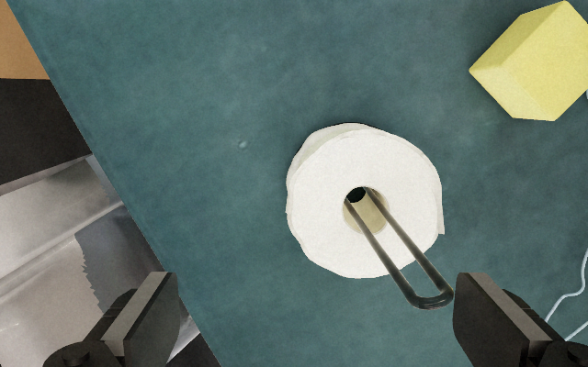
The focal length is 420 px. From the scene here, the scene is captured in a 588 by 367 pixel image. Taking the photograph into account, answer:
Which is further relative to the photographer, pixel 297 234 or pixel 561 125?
pixel 561 125

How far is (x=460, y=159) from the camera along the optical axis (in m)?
0.446

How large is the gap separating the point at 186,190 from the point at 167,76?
0.119m

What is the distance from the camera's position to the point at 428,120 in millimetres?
437

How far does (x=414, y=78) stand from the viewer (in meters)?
0.427

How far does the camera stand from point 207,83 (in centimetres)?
42.5

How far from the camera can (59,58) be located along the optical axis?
1.370 feet

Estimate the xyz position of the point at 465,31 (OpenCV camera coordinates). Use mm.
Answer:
(170, -150, 417)

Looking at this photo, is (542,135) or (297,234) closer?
(297,234)

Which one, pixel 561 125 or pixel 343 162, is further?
pixel 561 125

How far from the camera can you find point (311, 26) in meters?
0.414

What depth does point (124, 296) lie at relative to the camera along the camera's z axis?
118 millimetres

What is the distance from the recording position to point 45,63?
419 mm

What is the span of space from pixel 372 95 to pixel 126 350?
379 mm

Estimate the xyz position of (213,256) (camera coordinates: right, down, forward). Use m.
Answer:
(-0.089, 0.081, 0.468)

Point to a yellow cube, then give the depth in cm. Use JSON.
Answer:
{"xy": [533, 71], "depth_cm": 35.7}

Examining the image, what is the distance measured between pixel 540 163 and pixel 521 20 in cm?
15.0

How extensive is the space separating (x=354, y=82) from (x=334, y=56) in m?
0.032
